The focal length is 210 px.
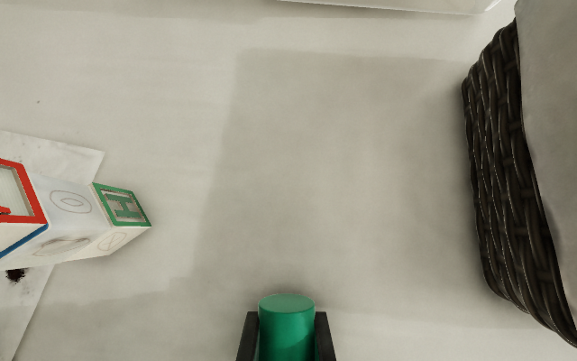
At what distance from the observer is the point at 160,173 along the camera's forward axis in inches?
5.74

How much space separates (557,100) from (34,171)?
0.295 meters

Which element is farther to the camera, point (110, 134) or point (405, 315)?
point (110, 134)

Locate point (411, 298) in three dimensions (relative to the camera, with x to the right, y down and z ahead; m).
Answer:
(0.074, 0.071, 0.125)

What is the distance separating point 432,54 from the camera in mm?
165

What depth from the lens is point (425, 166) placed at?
0.473ft

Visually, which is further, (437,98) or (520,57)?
(437,98)

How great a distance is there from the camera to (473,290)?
126mm

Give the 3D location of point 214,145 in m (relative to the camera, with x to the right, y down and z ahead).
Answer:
(-0.054, -0.025, 0.150)

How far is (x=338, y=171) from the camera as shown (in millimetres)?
144

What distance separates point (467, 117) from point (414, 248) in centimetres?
10.0

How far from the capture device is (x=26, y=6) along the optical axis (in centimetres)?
18.3

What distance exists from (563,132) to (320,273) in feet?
0.415

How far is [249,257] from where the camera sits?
0.434 feet

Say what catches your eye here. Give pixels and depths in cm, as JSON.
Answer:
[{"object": "green cylinder", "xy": [277, 344], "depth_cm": 8.8}, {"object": "small cube block", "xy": [118, 214], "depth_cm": 11.6}]

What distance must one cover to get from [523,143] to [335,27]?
15.0 centimetres

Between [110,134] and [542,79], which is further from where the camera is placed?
[110,134]

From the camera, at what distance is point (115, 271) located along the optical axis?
0.431 feet
